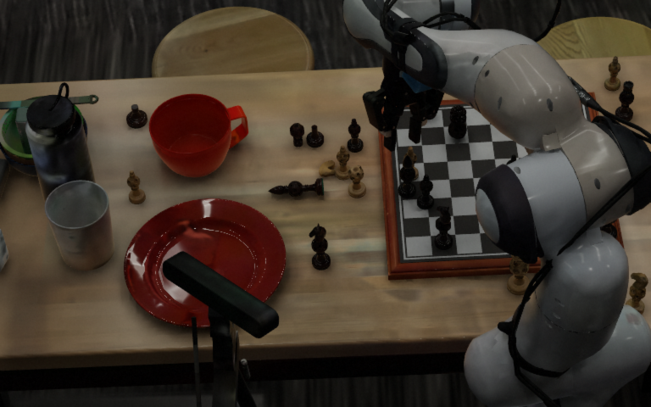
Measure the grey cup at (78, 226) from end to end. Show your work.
Actual span ≈ 14.5 cm
Endpoints: (73, 180), (84, 270)
Apparent span = √((84 − 73)² + (270 − 180)²) = 91 px
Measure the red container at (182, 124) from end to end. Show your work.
Actual span ≈ 14.2 cm
Endpoints: (165, 162), (219, 101)
Apparent span = √((219 − 165)² + (162 − 101)²) = 81 px
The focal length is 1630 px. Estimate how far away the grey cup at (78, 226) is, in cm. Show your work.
Depth = focal length × actual span / apparent span = 1630 × 14.5 / 91 = 259.7 cm
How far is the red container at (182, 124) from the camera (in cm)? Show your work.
Depth = focal length × actual span / apparent span = 1630 × 14.2 / 81 = 285.8 cm
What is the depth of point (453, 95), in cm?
202.7
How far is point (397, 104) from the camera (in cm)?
235.7
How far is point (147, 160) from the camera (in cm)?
276.4
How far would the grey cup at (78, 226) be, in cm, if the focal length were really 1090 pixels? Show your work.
Depth = focal length × actual span / apparent span = 1090 × 14.5 / 91 = 173.7 cm
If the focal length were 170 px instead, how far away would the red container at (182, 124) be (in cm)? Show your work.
Depth = focal length × actual span / apparent span = 170 × 14.2 / 81 = 29.8 cm
